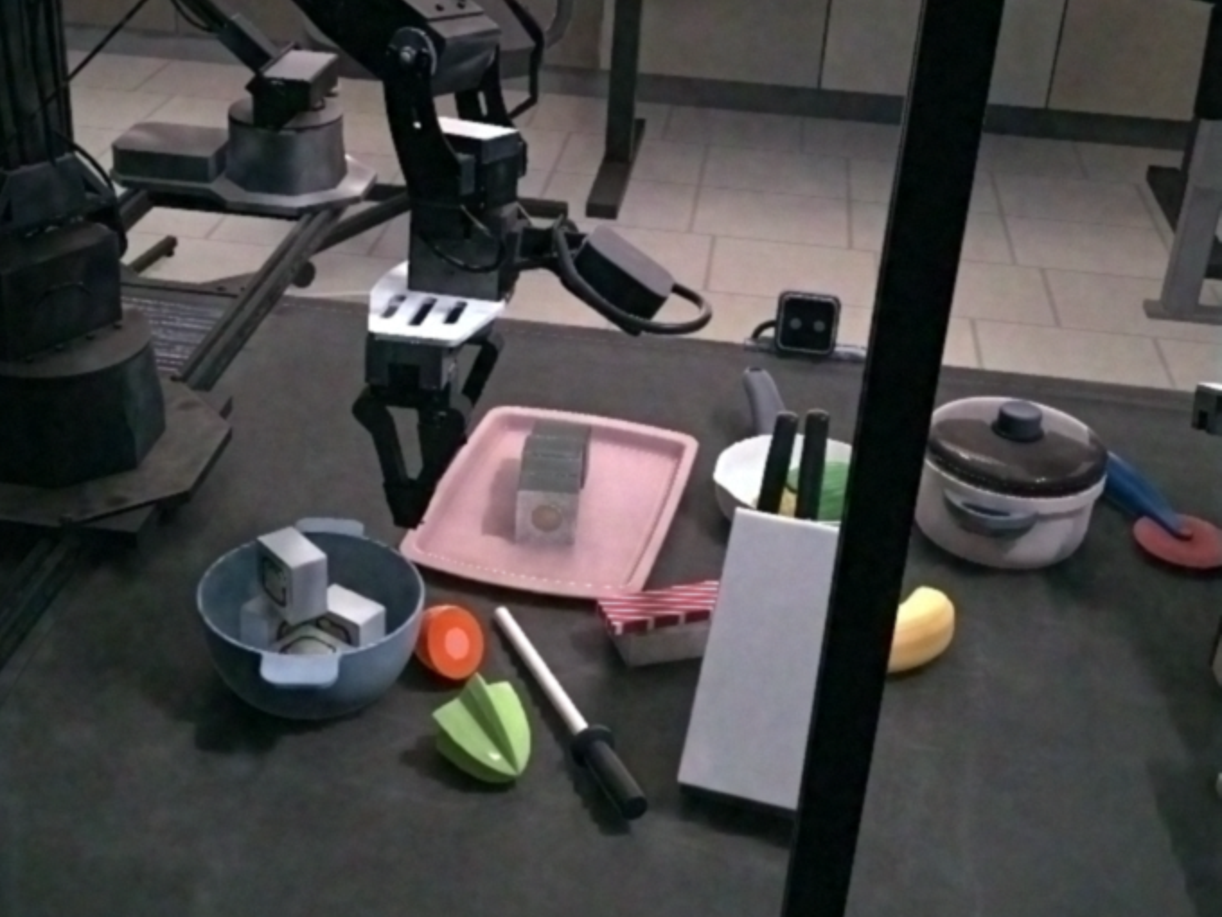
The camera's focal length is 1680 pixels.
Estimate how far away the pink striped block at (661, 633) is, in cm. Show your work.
Actual size ≈ 4.0 cm
Endpoints: (655, 589), (666, 661)
Size in the image = √((666 − 655)² + (661 − 589)²) = 73 px
Depth = focal length × actual size / size in the image = 1680 × 4.0 / 73 = 92.1 cm
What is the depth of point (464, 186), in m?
0.765
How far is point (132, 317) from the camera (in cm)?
106.3
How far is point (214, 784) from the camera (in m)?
0.825
